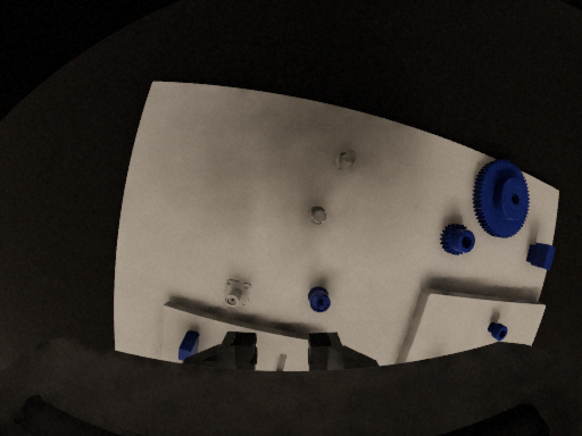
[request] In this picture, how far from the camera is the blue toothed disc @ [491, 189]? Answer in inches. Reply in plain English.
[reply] Estimated at 6.5 inches.
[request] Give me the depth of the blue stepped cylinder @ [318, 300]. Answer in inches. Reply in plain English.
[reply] Depth: 6.5 inches.
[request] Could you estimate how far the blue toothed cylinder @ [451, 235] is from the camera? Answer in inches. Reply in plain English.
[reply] 6.6 inches, roughly.
